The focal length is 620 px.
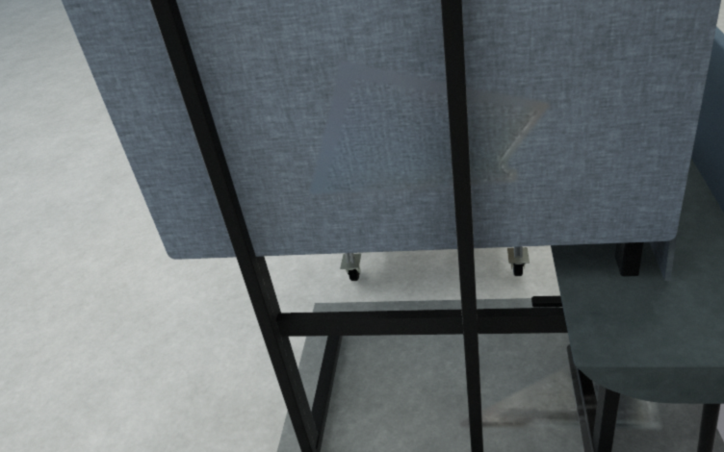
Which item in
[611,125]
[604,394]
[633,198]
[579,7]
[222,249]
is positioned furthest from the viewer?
[604,394]

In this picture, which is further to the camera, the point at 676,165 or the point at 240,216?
the point at 240,216

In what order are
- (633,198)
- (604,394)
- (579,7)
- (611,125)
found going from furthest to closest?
1. (604,394)
2. (633,198)
3. (611,125)
4. (579,7)

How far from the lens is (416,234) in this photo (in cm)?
82.9

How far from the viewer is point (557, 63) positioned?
66.9 cm

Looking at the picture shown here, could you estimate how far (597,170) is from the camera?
0.741 m

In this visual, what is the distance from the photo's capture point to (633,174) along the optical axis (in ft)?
2.421

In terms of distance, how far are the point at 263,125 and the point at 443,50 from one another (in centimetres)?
23.4

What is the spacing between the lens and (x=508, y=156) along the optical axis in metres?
0.743

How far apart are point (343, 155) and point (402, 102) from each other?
103 millimetres

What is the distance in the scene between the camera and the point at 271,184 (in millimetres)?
808

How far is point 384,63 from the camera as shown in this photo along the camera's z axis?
69.2 cm

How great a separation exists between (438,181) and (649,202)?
25.6cm

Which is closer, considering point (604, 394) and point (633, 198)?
point (633, 198)

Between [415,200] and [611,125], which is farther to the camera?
[415,200]

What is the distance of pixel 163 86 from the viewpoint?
0.741 metres

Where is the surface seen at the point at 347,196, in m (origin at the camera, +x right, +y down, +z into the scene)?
(-0.019, -0.038, 0.806)

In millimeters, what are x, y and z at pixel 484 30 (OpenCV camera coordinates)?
(129, -207, 657)

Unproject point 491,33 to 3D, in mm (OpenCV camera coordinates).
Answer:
(137, -204, 658)

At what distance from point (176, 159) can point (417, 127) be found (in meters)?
0.313

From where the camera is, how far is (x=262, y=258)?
96.2 centimetres

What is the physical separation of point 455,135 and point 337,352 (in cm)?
83.3

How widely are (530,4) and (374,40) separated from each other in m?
0.166
